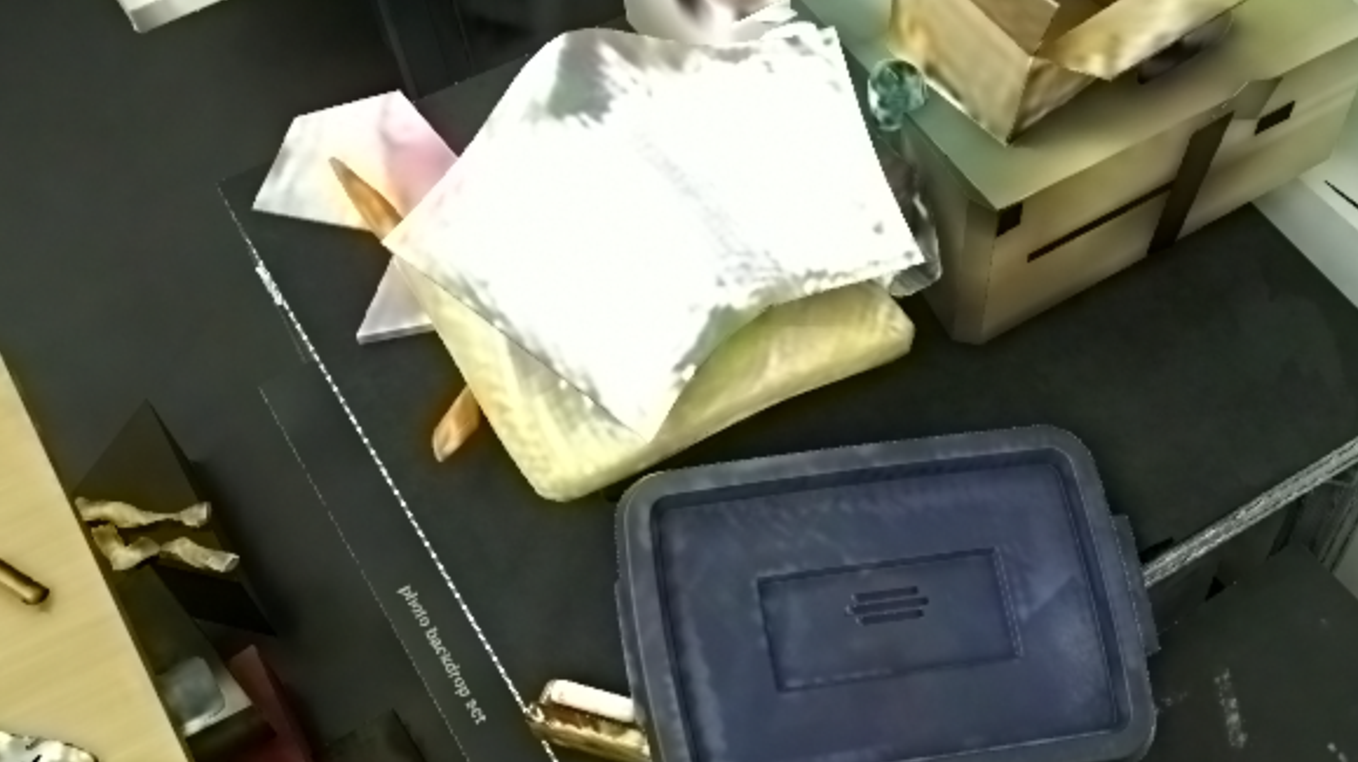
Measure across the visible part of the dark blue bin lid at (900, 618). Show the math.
True span ≈ 39.4 cm
Opposite edges: (626, 662), (1144, 580)
Span in pixels = √((1144 − 626)² + (662 − 580)²) = 524 px
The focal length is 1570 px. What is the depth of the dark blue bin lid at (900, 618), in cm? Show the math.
Distance = focal length × true span / span in pixels = 1570 × 39.4 / 524 = 118.0 cm
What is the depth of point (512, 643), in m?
1.167
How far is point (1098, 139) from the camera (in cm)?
121.8
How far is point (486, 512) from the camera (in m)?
1.224
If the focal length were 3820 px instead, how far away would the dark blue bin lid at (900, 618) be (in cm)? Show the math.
Distance = focal length × true span / span in pixels = 3820 × 39.4 / 524 = 287.2 cm
